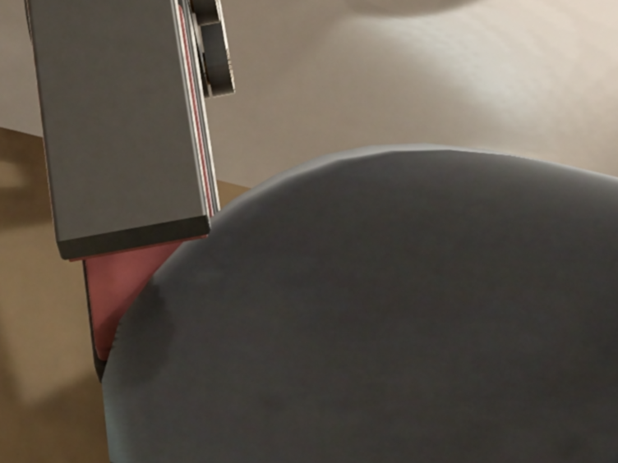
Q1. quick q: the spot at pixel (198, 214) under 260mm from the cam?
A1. no

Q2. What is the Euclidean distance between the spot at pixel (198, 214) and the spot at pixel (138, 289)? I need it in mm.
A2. 34mm

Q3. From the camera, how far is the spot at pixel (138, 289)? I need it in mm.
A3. 492mm

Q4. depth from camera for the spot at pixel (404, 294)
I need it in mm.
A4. 472mm

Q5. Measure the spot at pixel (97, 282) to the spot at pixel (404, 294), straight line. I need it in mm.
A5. 53mm

